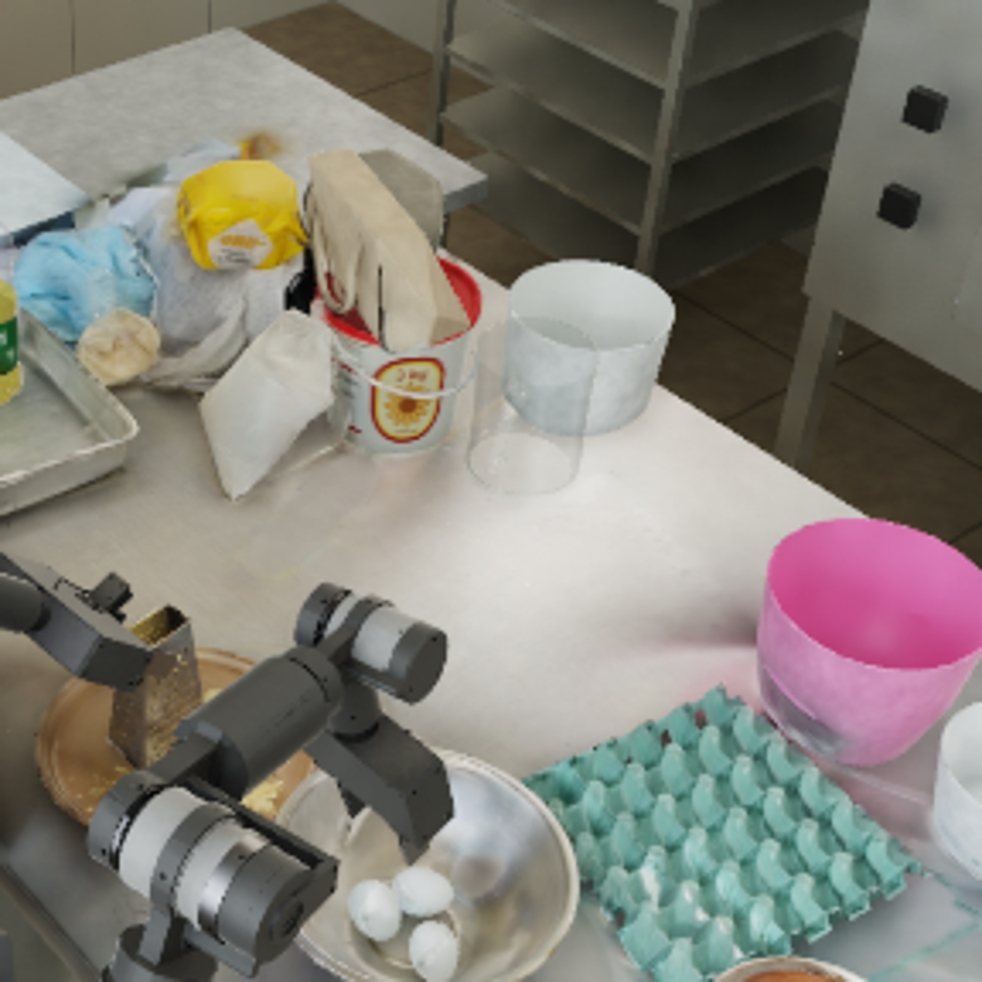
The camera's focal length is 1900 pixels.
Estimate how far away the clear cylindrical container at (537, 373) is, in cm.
227.4
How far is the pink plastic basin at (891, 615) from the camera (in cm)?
201.0
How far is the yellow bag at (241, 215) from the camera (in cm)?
241.7
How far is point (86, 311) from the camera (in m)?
2.439
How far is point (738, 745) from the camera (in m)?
1.915
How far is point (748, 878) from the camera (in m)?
1.780
